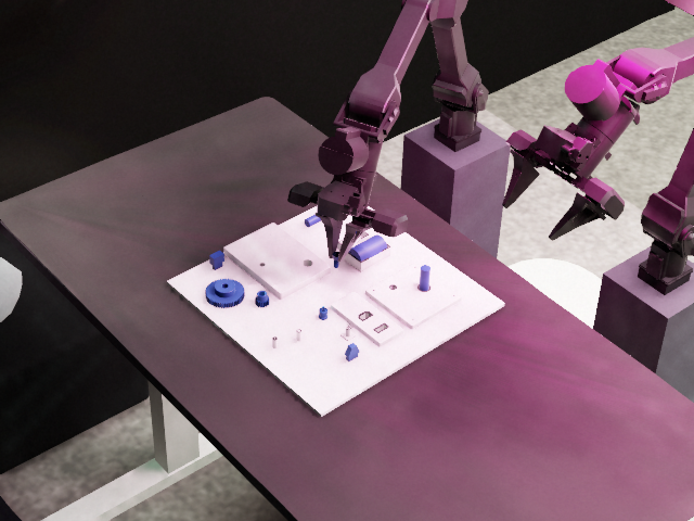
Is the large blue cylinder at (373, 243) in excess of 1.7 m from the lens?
yes

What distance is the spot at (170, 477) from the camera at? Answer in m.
2.97

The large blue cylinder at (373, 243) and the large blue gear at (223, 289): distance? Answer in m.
0.26

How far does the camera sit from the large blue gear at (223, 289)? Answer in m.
2.21

